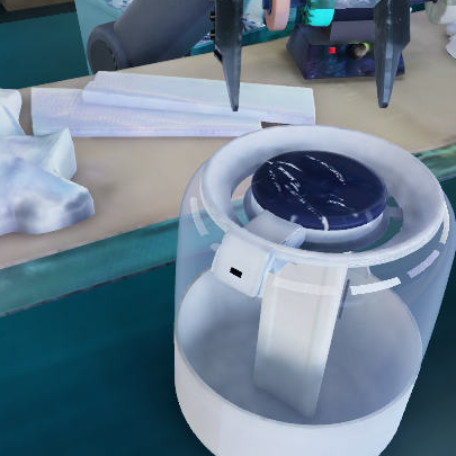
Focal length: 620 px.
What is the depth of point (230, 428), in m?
0.38
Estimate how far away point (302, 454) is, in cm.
37.4
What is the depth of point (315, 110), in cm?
81.9
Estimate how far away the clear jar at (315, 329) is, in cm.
35.5
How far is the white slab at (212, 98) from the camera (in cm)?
81.1
